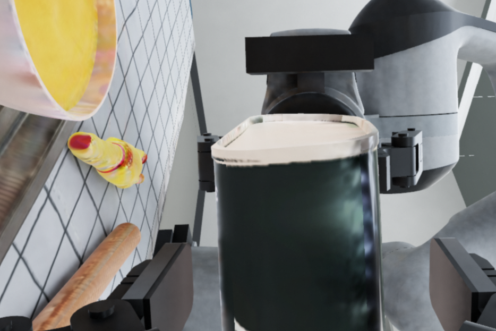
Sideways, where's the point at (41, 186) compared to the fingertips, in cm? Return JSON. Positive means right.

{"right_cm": -15.0}

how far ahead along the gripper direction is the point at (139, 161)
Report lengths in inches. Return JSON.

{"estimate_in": 10.5}

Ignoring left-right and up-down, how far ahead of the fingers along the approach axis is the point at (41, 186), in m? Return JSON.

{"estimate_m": 0.118}

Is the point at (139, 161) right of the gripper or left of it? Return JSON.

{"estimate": "left"}

